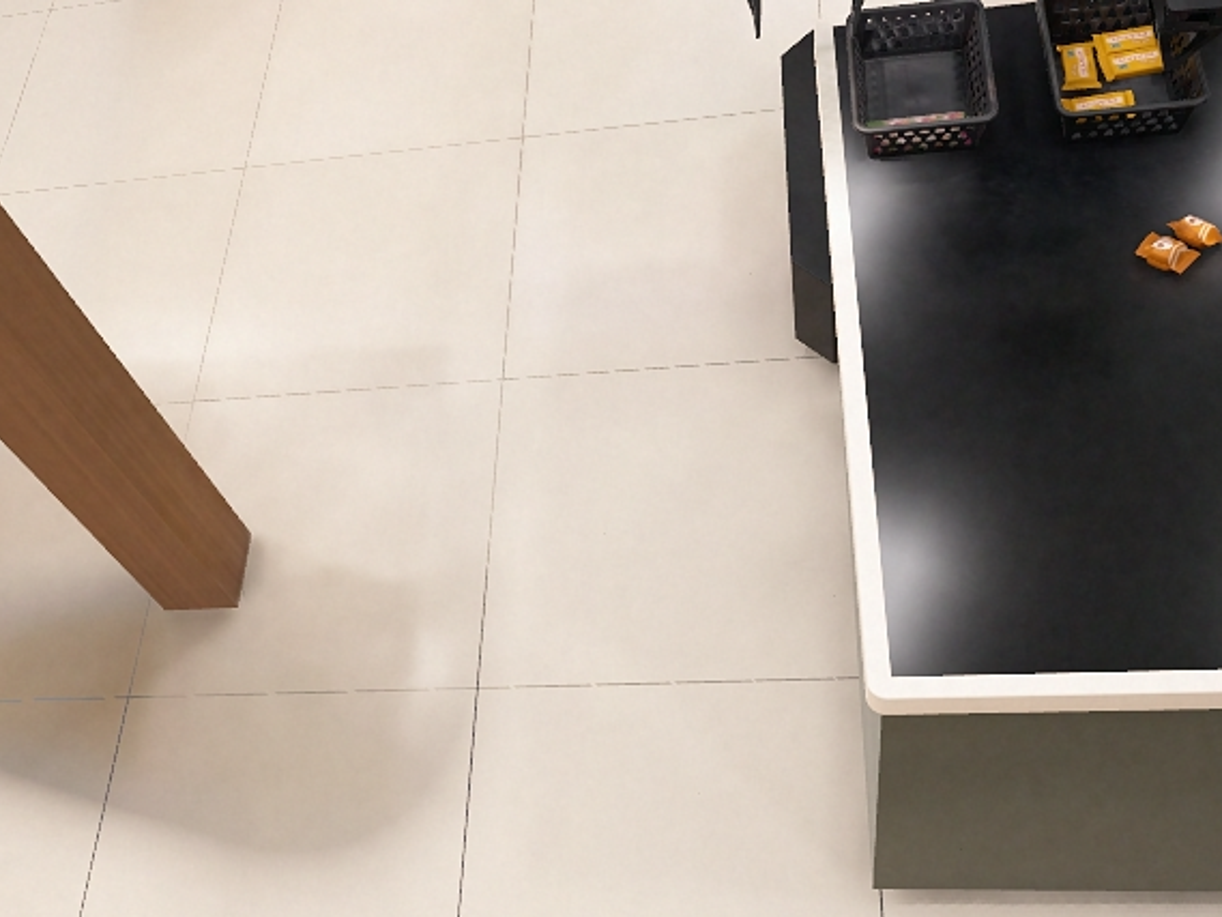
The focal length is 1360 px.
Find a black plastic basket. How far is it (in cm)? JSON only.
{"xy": [948, 80], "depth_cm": 160.6}
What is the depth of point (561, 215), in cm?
271.4
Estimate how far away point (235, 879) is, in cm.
214.8
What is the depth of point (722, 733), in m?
2.11
